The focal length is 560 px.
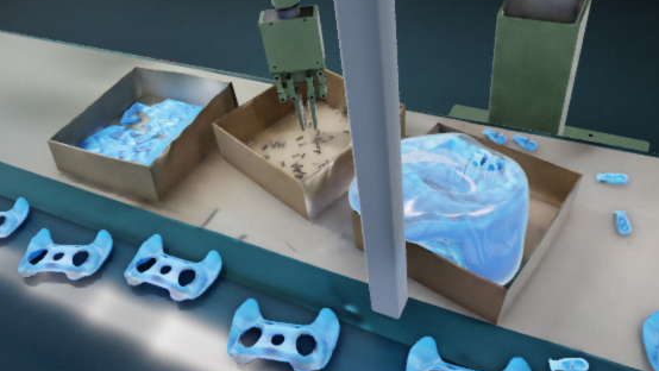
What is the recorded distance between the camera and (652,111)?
2092mm

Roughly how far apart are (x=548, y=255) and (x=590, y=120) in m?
1.48

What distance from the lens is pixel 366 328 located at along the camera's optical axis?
76.2cm

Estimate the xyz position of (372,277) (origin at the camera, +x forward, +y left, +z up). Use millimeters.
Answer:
(722, -55, -118)

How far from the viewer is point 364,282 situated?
2.674ft

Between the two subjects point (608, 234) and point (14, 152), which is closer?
point (608, 234)

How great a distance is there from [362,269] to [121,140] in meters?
0.57

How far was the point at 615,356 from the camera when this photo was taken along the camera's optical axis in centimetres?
69.4

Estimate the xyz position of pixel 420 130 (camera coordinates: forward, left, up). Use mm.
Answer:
(1037, -167, 102)

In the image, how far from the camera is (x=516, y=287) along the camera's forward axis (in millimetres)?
736

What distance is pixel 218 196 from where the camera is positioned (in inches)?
38.46

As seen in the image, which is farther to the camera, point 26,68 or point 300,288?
point 26,68

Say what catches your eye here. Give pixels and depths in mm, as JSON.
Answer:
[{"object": "blue controller shell", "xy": [42, 244], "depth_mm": 939}, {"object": "container", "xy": [162, 148], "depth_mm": 1067}]

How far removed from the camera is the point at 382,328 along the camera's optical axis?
759 millimetres

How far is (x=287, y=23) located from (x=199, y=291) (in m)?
0.43

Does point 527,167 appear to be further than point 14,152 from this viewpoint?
No

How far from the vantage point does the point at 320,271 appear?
2.749 feet

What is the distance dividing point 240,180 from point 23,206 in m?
0.39
